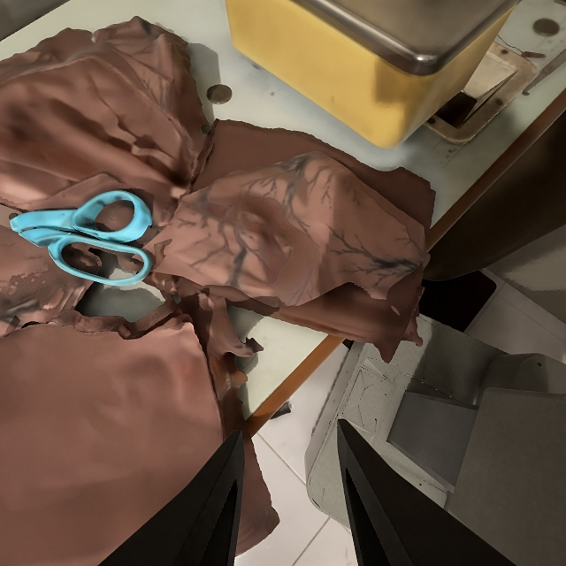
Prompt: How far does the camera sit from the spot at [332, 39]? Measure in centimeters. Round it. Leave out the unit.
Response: 20

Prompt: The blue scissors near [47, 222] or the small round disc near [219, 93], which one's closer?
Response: blue scissors

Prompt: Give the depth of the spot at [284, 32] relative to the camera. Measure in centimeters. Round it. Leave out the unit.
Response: 23

